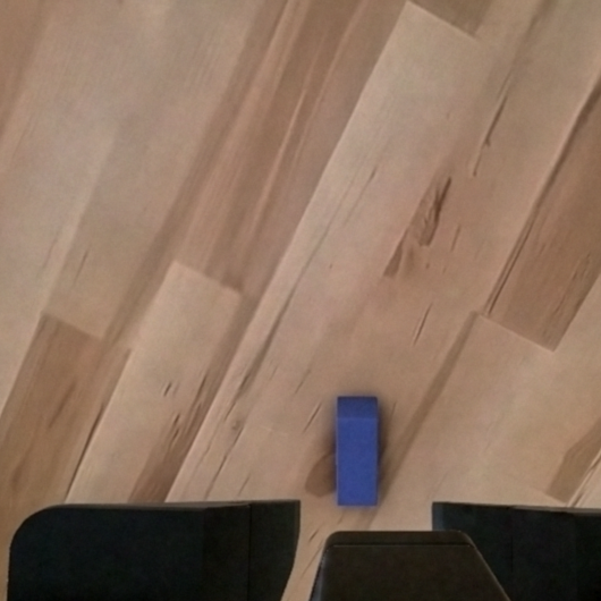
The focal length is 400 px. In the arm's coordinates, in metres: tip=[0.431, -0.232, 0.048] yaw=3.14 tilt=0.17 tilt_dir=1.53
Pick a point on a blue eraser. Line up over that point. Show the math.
Blue eraser: pixel (361, 431)
Spot straight below the gripper: (361, 438)
Offset right in the picture: about 0.000 m
Offset up in the picture: about 0.004 m
Picture right, in the arm's axes = (cos(yaw), sin(yaw)) = (cos(3.14), sin(3.14)) = (-1.000, 0.002)
Picture up, in the arm's axes = (-sin(yaw), cos(yaw)) = (-0.002, -1.000)
Move = offset right * picture right + offset up * picture up = 0.000 * (-1.000, 0.002) + 0.004 * (-0.002, -1.000) = (0.000, -0.004) m
New position = tip + move = (0.431, -0.232) + (0.000, -0.004) = (0.431, -0.236) m
Distance to move = sqrt(0.000^2 + (-0.004)^2) = 0.004 m
Lined up already (within 0.02 m)? 0.004 < 0.02, so yes
